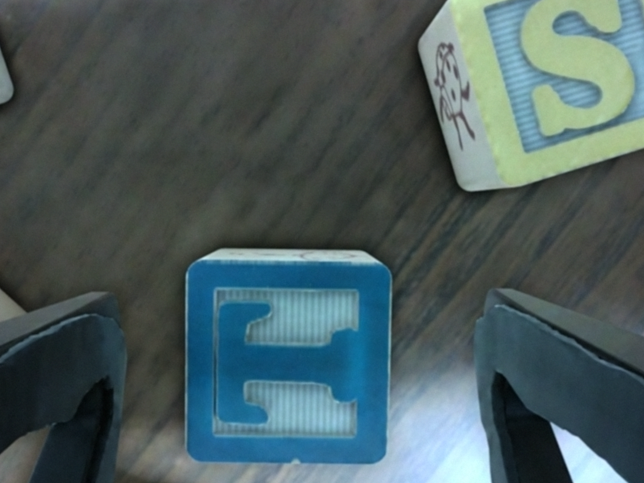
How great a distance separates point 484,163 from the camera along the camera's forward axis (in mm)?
115

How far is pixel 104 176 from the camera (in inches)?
5.38

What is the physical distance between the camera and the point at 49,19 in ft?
0.44

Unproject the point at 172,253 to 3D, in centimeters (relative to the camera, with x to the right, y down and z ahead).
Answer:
(-2.8, 0.2, 13.8)

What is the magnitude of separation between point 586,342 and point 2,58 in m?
0.11

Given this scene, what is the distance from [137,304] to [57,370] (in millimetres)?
64

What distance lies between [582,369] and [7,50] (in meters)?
0.12

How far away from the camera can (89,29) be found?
13.5cm

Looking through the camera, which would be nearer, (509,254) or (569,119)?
(569,119)

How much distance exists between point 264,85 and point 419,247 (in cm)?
4.2

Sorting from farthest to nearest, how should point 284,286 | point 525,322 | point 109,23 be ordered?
1. point 109,23
2. point 284,286
3. point 525,322

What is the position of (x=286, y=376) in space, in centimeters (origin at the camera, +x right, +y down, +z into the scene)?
(-0.5, 2.0, 10.9)

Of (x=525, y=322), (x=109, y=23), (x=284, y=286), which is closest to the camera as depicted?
(x=525, y=322)

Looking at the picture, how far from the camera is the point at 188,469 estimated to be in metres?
0.14

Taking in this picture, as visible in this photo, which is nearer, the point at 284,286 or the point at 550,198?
the point at 284,286

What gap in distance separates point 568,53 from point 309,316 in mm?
53

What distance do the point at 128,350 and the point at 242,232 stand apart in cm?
3.1

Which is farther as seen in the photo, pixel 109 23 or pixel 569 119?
pixel 109 23

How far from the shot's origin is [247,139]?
0.14m

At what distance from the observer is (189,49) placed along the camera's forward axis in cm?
13.6

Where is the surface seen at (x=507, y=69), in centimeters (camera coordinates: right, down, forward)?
(2.7, -2.5, 10.8)

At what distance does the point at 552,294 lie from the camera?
14.0cm

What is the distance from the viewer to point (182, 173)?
0.14 metres
